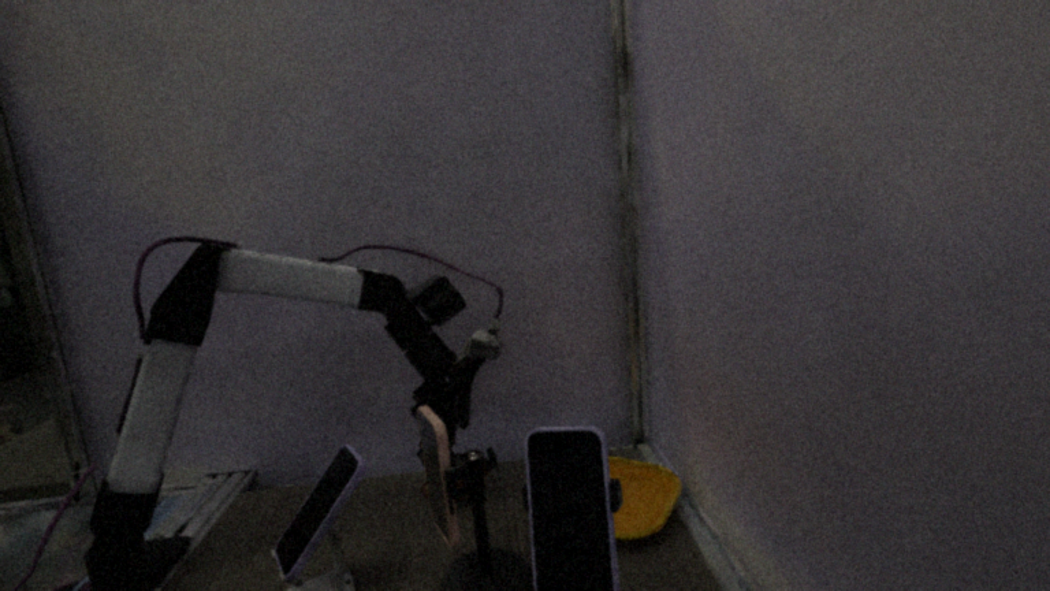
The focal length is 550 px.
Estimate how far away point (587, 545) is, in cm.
47.3
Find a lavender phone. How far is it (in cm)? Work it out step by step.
Pixel: (574, 471)
Endpoints: (529, 512), (610, 506)
Size in the image = sqrt((610 - 529)^2 + (512 - 506)^2) = 81 px
Actual size: about 7.5 cm
Distance from the camera = focal length * actual size / size in the image = 550 * 7.5 / 81 = 50.9 cm
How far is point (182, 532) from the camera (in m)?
0.84
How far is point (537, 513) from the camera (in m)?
0.49
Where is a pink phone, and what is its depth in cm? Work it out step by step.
Pixel: (435, 445)
Endpoints: (430, 407), (448, 545)
Size in the image = sqrt((448 - 430)^2 + (545 - 407)^2) = 139 px
Actual size: about 16.0 cm
Distance from the camera = focal length * actual size / size in the image = 550 * 16.0 / 139 = 63.3 cm
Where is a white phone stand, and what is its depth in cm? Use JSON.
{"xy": [339, 571], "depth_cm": 67.7}
